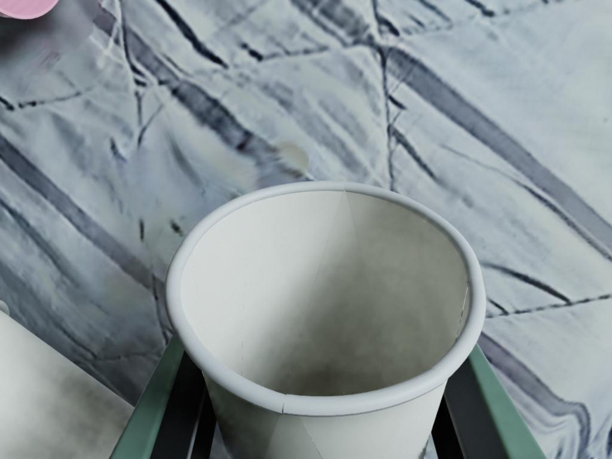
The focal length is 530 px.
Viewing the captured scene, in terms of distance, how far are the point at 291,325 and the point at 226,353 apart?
0.026m

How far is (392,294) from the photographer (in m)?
0.149

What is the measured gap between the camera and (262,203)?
0.466 ft

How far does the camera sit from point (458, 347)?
0.094 meters

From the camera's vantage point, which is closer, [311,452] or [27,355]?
[311,452]

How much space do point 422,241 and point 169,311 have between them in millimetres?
64

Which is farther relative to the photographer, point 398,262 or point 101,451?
point 101,451

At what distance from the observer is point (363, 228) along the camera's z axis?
14.7 centimetres

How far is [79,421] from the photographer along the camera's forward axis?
0.588ft

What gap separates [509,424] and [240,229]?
0.079 m

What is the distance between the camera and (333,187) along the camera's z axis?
0.472 feet

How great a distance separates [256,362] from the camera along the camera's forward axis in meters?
0.162

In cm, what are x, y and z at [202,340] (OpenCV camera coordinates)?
(-2.5, 2.7, 12.8)

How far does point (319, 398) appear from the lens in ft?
0.281

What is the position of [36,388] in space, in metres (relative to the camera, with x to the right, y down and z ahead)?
(-0.091, 0.054, 0.179)

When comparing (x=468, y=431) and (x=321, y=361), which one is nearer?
(x=468, y=431)

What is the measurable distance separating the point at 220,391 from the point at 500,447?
0.195 ft

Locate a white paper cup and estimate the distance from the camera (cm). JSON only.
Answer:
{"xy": [372, 280], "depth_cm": 15.3}
